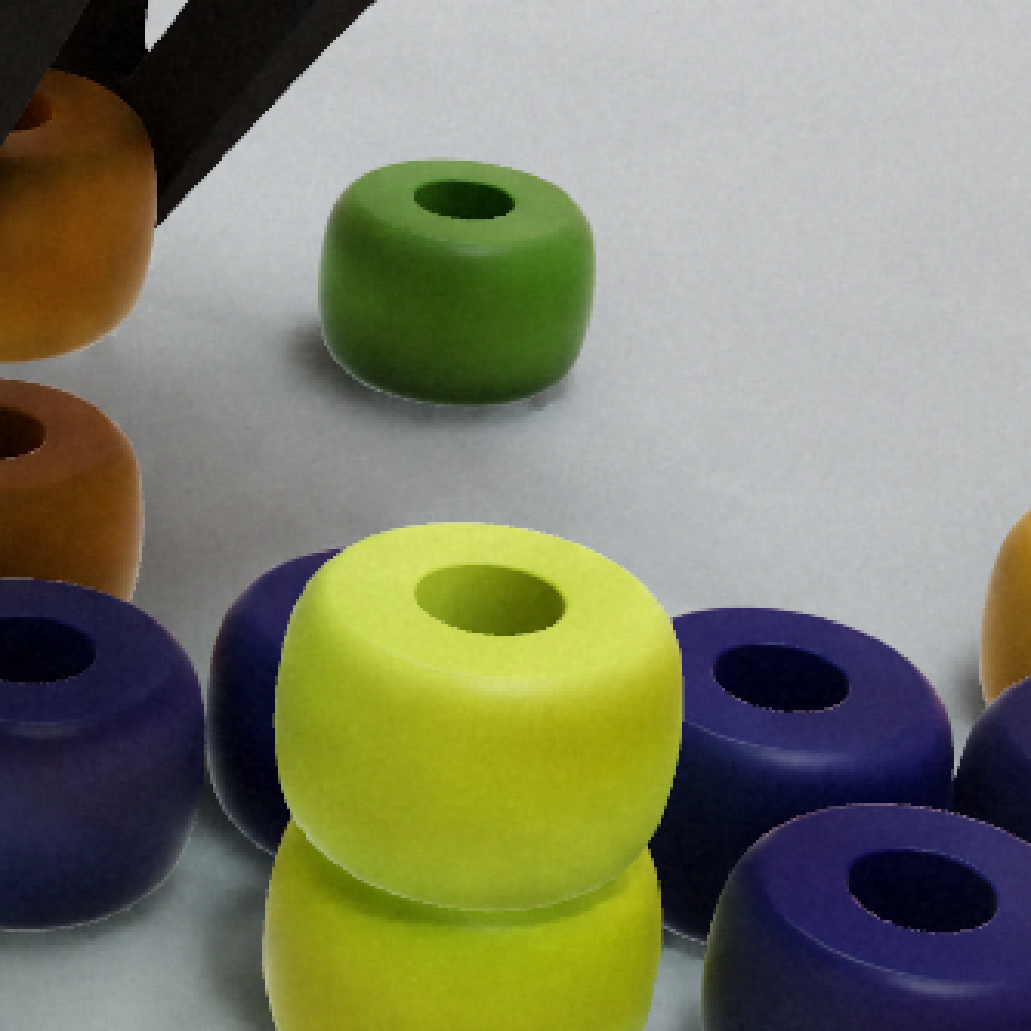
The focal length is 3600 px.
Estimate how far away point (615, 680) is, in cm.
24.4
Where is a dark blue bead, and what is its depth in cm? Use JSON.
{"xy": [976, 1014], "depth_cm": 24.4}
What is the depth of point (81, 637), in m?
0.283
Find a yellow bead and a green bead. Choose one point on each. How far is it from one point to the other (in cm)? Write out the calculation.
Yellow bead: at (418, 763), depth ≈ 24.2 cm
Green bead: at (421, 328), depth ≈ 36.2 cm
Difference in the image plane ≈ 2.9 cm
Depth difference = 36.2 − 24.2 = 12.0 cm
Straight-line distance = √(difference in the image plane² + depth difference²) = √(2.9² + 12.0²) = 12.3 cm
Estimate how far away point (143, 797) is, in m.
0.272
